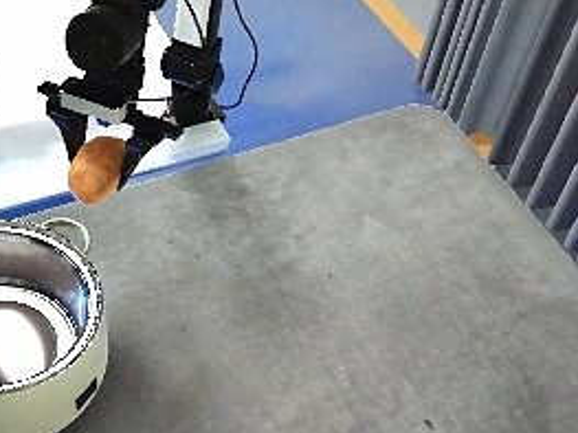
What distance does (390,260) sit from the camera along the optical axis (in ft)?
4.60

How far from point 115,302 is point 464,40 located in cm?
154.5

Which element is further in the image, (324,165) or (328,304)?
(324,165)

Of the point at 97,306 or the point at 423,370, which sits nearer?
the point at 97,306

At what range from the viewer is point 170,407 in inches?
47.07

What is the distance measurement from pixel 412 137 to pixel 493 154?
108.1 centimetres

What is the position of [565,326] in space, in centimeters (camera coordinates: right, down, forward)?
(36.4, 14.5, 136.9)

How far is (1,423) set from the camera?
1.06 metres

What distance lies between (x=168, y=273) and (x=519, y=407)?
473 millimetres

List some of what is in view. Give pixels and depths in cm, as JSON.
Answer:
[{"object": "orange brown potato", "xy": [93, 170], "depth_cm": 111.4}]

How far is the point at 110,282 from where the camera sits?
1306 millimetres

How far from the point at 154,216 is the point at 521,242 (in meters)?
0.52

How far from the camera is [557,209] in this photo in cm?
246.1

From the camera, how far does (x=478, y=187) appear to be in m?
1.52

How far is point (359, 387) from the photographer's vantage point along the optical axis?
4.116 ft

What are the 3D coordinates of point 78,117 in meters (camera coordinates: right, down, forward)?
(-0.235, -0.110, 1.135)

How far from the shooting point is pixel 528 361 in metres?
1.32
